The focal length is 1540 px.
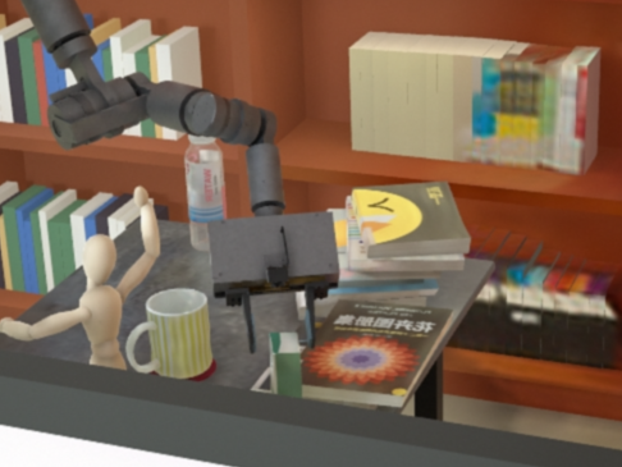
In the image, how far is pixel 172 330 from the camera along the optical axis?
1.963 meters

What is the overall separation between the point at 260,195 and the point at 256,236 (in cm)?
5.7

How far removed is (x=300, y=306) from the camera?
7.010ft

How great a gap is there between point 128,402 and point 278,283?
0.728 m

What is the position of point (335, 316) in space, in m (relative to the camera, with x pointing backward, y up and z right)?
(-2.051, -0.111, 0.033)

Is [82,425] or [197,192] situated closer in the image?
[82,425]

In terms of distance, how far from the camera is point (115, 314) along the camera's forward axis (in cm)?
141.8

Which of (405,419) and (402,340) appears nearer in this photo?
(405,419)

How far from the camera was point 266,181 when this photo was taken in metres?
1.883

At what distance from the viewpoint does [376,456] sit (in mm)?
1023

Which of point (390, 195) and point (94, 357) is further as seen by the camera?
point (390, 195)

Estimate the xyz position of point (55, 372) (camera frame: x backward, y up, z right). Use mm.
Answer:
(-1120, -101, -185)

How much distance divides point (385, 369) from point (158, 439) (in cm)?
84.4

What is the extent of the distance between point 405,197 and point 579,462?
50.67 inches

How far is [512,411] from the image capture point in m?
3.350

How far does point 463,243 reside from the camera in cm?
211.9

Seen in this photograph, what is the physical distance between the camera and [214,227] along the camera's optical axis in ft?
6.079
